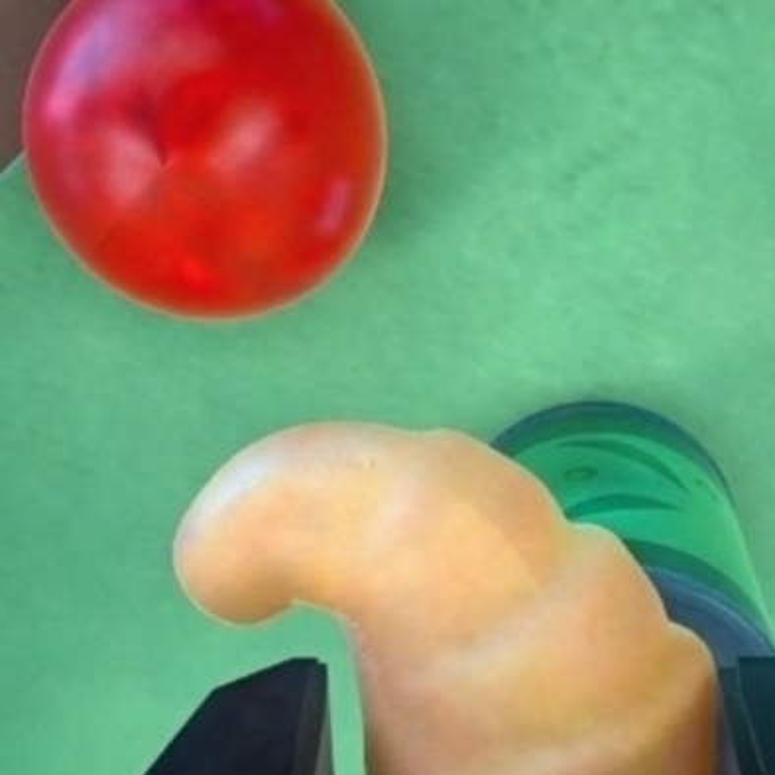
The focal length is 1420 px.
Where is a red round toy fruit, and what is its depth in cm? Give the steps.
Position in the image: (242, 168)
Endpoints: (26, 160), (385, 160)
Span in the image = 385 − 26 = 359 px
Real span ≈ 4.2 cm
Distance from the camera = focal length × real span / span in the image = 1420 × 4.2 / 359 = 16.6 cm
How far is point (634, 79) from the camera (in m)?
0.20
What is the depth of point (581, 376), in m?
0.22
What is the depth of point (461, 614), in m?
0.12
